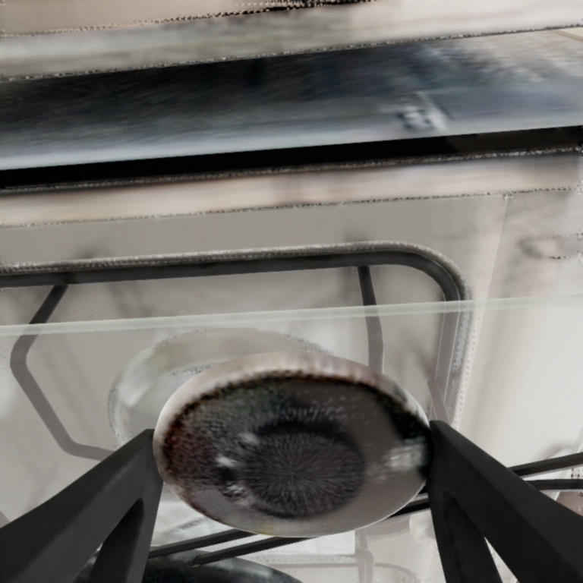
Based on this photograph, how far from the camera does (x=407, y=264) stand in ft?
0.51

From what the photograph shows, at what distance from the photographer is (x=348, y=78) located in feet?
0.84

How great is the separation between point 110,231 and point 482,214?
0.12m

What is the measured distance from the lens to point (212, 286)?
0.552 feet

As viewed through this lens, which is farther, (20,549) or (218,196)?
(218,196)

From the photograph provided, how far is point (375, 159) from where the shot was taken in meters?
0.14

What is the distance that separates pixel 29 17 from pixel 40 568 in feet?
0.39

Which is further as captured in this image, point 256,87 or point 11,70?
point 256,87

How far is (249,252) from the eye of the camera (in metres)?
0.15

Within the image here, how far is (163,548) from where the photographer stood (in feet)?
0.55

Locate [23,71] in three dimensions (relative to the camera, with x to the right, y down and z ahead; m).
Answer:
(-0.071, -0.058, 0.121)

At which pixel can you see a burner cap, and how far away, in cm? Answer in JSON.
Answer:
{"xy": [290, 467], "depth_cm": 10.1}

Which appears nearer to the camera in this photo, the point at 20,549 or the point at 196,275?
the point at 20,549

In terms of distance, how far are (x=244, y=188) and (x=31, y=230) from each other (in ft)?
0.24

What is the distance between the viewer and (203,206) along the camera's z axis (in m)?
0.14

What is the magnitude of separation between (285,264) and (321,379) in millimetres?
75

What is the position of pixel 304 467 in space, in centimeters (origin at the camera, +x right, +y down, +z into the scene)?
(0.3, 3.9, 10.1)

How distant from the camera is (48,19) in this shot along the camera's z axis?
4.36 inches
